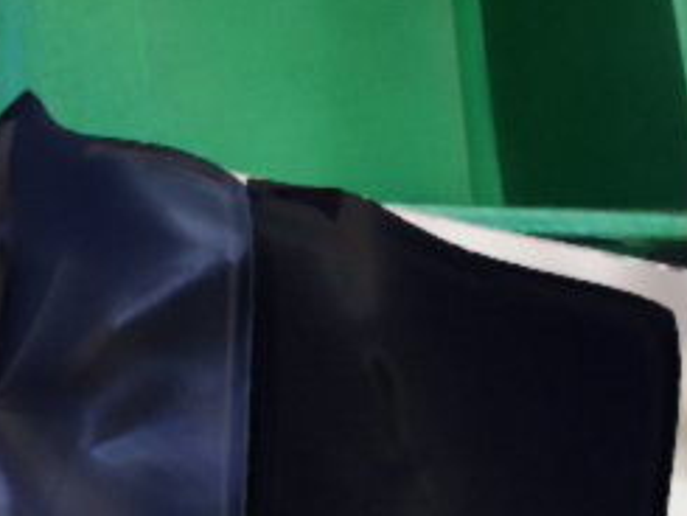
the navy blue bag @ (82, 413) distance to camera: 3.1 m
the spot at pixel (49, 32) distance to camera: 4.3 m
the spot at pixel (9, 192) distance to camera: 3.1 m
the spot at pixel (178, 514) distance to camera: 3.1 m
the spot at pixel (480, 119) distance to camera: 4.3 m
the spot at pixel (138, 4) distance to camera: 4.3 m
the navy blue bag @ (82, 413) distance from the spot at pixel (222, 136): 1.2 m
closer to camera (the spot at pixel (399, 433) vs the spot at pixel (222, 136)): the spot at pixel (399, 433)
